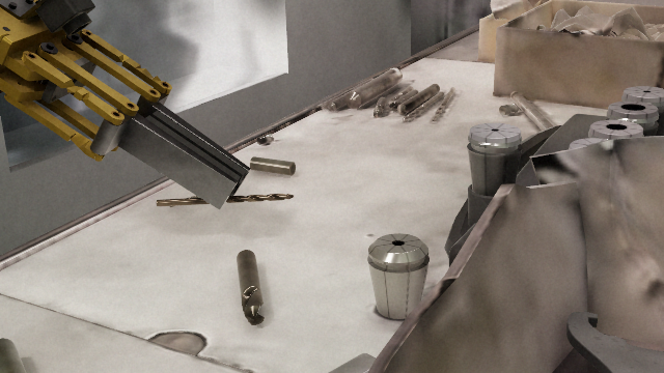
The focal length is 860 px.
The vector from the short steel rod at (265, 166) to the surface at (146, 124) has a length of 0.15 meters.
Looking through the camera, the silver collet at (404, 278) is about 0.43 meters away.
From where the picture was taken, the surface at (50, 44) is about 0.51 meters away.
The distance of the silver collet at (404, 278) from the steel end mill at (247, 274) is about 0.09 meters.
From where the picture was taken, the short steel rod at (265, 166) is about 0.65 meters away.
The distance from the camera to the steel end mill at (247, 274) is 0.47 meters.
